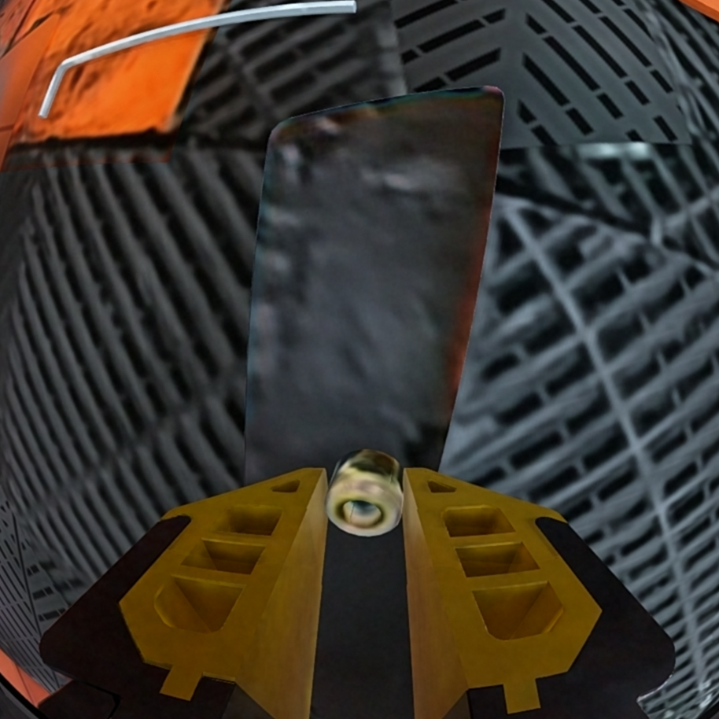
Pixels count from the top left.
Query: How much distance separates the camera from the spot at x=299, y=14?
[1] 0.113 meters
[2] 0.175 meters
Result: 1
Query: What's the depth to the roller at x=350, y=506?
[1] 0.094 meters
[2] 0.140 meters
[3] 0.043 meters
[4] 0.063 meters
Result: 1
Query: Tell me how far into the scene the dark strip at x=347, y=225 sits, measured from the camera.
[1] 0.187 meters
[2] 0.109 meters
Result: 2
